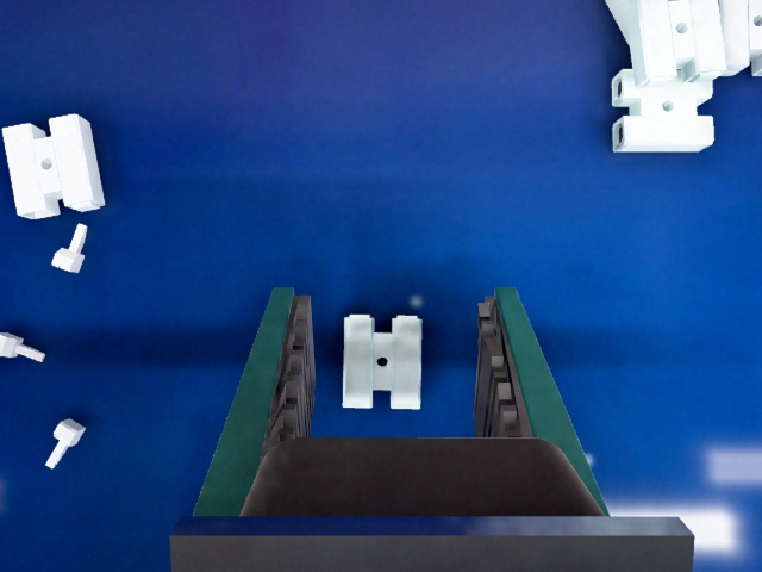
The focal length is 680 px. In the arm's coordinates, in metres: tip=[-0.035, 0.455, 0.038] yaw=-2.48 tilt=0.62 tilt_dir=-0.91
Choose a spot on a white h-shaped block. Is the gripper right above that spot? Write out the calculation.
White h-shaped block: pixel (406, 346)
Where the gripper would land: (392, 336)
Gap right in the picture ≈ 0.002 m
Gap up in the picture ≈ -0.002 m
Picture right, in the arm's axes = (cos(yaw), sin(yaw)) = (cos(-2.48), sin(-2.48)) = (-0.789, -0.614)
Picture up, in the arm's axes = (-sin(yaw), cos(yaw)) = (0.614, -0.789)
Move = gap right × picture right + gap up × picture up = 0.002 × (-0.789, -0.614) + (-0.002) × (0.614, -0.789) = (-0.003, 0.000) m
Goal = tip + move = (-0.035, 0.455) + (-0.003, 0.000) = (-0.038, 0.455) m
Length of the move = √((-0.003)² + 0.000²) = 0.003 m
Lined up (within 0.02 m)? 0.003 < 0.02, so yes
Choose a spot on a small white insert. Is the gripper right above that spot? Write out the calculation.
Small white insert: pixel (62, 261)
Where the gripper would land: (392, 336)
Gap right in the picture ≈ -0.076 m
Gap up in the picture ≈ 0.017 m
Picture right, in the arm's axes = (cos(yaw), sin(yaw)) = (cos(-2.48), sin(-2.48)) = (-0.789, -0.614)
Picture up, in the arm's axes = (-sin(yaw), cos(yaw)) = (0.614, -0.789)
Move = gap right × picture right + gap up × picture up = -0.076 × (-0.789, -0.614) + 0.017 × (0.614, -0.789) = (0.070, 0.033) m
Goal = tip + move = (-0.035, 0.455) + (0.070, 0.033) = (0.035, 0.488) m
Length of the move = √(0.070² + 0.033²) = 0.077 m
Lined up (within 0.02 m)? 0.077 ≥ 0.02, so no
